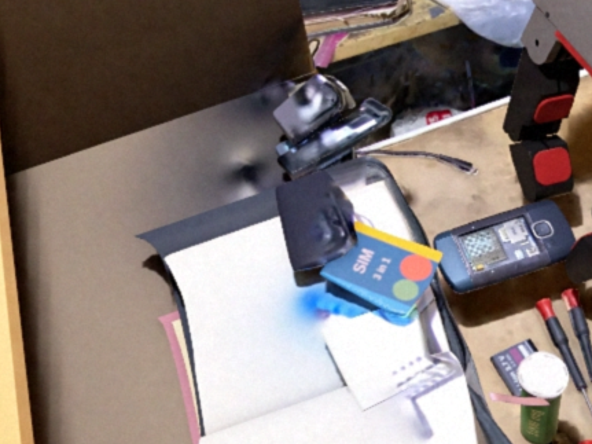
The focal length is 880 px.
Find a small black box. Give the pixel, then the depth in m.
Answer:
[311, 239], 0.625 m

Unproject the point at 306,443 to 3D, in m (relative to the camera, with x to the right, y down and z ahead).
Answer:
(0.007, 0.136, 0.548)

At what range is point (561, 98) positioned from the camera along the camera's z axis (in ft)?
2.379

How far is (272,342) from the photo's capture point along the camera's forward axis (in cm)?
60.9

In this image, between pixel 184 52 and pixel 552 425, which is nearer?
pixel 552 425

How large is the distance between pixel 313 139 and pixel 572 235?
0.767 ft

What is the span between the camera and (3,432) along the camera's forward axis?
35.8 centimetres

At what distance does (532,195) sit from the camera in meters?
0.767

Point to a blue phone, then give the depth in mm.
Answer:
(504, 238), 754 mm

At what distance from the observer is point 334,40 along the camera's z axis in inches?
45.05

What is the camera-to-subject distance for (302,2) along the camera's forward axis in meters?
1.132

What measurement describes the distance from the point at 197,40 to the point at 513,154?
0.297 meters

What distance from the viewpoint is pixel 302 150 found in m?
0.740

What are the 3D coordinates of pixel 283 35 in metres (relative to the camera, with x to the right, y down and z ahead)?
(-0.011, -0.167, 0.780)

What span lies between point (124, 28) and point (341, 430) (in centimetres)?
37.8

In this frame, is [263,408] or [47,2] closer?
[263,408]

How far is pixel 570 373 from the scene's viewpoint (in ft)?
2.423

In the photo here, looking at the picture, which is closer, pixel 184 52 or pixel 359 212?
pixel 359 212

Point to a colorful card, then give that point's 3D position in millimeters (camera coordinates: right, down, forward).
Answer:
[381,276], at (58, 37, 605)

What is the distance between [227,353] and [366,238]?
12.6 centimetres
